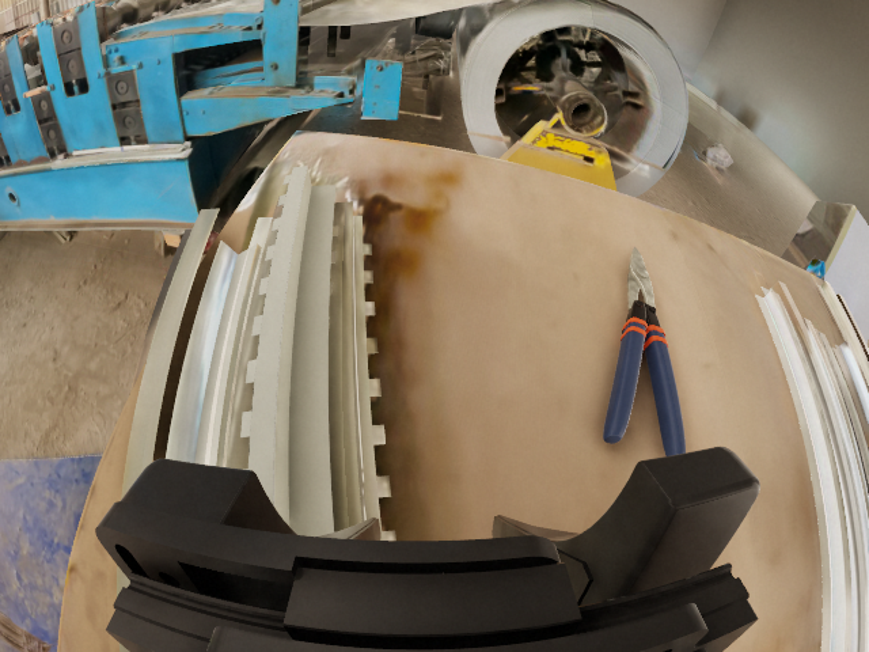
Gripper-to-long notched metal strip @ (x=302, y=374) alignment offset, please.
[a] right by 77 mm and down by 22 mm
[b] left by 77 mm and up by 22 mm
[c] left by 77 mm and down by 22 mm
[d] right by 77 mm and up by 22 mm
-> [b]
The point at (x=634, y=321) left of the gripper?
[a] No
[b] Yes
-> [a]
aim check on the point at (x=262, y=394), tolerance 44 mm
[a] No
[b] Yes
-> [a]
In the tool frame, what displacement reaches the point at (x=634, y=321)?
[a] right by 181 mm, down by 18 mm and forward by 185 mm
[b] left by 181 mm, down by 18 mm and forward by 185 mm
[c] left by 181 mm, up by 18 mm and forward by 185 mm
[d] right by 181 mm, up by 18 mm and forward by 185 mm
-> [d]
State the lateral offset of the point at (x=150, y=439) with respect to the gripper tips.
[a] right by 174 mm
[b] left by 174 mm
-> [b]
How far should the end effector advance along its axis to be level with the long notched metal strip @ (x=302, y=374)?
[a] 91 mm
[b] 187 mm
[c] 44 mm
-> [a]
